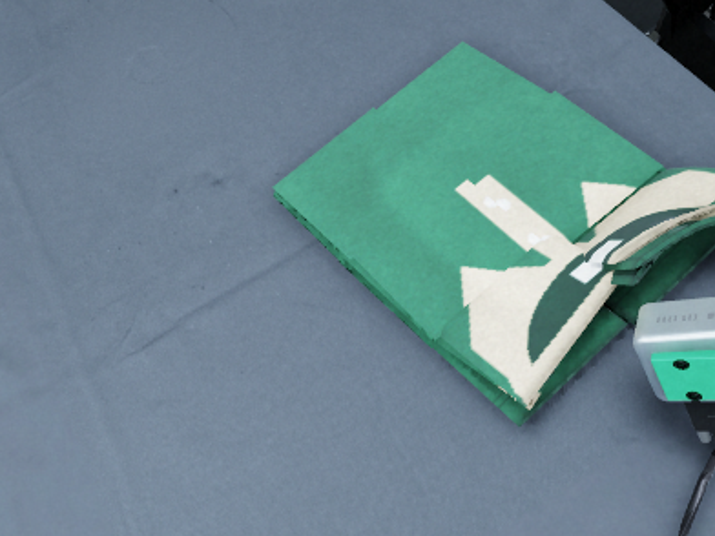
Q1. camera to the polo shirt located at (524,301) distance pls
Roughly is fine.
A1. 0.40 meters

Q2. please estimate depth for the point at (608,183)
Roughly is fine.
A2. 0.44 meters

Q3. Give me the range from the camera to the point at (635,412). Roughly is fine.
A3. 0.40 meters

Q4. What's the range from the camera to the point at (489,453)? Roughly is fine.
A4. 0.40 meters

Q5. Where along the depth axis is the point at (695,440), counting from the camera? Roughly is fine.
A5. 0.38 meters

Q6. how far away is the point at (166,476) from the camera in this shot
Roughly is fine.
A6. 0.41 meters

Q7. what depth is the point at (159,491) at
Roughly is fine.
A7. 0.41 meters

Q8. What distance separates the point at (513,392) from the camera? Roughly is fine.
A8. 0.37 meters

